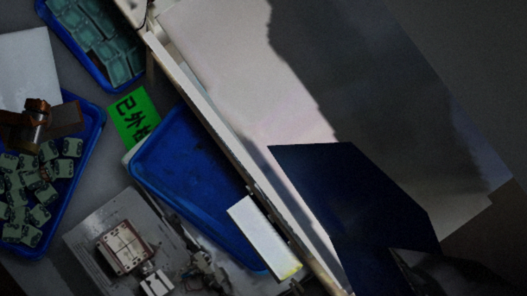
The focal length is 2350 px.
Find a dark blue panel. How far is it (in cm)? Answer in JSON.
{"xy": [373, 217], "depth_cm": 397.9}
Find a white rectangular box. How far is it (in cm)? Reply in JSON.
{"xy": [244, 214], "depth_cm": 420.9}
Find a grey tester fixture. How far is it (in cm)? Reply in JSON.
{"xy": [145, 266], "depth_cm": 446.3}
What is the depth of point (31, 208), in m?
4.523
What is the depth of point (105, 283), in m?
4.452
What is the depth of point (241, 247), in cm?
448.0
